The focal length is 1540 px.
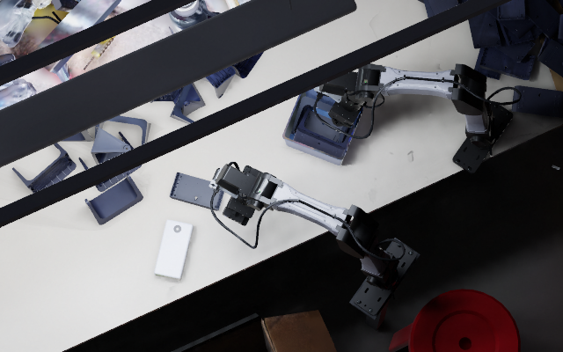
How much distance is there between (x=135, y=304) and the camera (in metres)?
4.020

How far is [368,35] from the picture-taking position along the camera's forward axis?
4.185m

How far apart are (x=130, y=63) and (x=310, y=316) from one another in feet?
5.010

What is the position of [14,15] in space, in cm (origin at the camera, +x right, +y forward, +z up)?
(-63.5, 367.6, 38.2)

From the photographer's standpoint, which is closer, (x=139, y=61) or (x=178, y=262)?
(x=139, y=61)

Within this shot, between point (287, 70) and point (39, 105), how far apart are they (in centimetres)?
119.5

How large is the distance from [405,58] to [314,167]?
39.1 cm

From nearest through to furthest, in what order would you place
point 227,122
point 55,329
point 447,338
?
1. point 227,122
2. point 55,329
3. point 447,338

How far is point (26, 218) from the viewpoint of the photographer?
13.393 ft

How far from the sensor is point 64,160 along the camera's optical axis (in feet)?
13.396

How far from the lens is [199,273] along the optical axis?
13.242ft

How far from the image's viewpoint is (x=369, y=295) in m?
4.000

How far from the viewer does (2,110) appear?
3089 millimetres

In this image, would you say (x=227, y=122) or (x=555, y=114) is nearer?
(x=227, y=122)

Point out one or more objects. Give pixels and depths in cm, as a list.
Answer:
- blue parts bin (313, 94): 409.4 cm
- panel (552, 24): 413.3 cm
- white power bank (178, 256): 401.9 cm
- bracket (142, 124): 407.0 cm

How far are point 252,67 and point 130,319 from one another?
0.752 m

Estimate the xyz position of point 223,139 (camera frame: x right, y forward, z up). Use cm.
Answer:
(-15.4, 412.3, 9.7)

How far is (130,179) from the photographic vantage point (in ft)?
13.141
